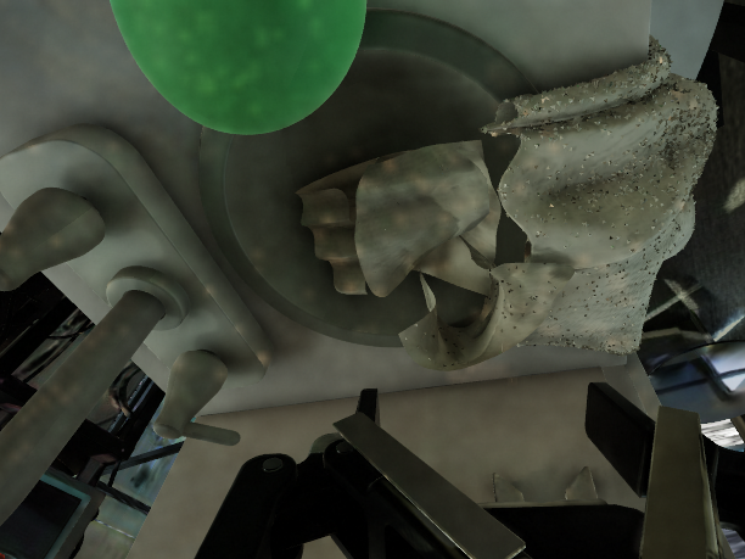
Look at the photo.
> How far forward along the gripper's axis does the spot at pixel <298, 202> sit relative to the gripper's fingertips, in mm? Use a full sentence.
Looking down the gripper's axis, the fingertips are behind the spot at pixel <298, 202> by 88 mm.
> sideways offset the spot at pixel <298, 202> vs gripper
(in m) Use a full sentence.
The side offset from the fingertips to the spot at pixel <298, 202> works out to 0.089 m left.
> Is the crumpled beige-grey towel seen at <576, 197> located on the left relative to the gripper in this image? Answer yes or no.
no
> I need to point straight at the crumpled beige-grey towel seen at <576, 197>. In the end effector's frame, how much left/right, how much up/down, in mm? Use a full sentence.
The sideways and vertical offset from the gripper's axis to the crumpled beige-grey towel seen at <576, 197> is 37 mm right and 78 mm up.
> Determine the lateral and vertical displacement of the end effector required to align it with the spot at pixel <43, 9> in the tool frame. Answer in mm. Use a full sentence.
To center the spot at pixel <43, 9> on the tool axis, the gripper moves 158 mm left and 144 mm up.
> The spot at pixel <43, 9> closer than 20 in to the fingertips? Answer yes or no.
yes
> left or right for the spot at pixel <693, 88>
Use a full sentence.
The spot at pixel <693, 88> is positioned to the gripper's right.
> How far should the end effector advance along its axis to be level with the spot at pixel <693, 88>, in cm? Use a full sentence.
The axial distance from the jaws to the spot at pixel <693, 88> is 1.6 cm.
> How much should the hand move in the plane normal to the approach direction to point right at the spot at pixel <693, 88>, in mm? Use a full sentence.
The alignment correction needed for the spot at pixel <693, 88> in the gripper's frame is 83 mm right and 120 mm up.
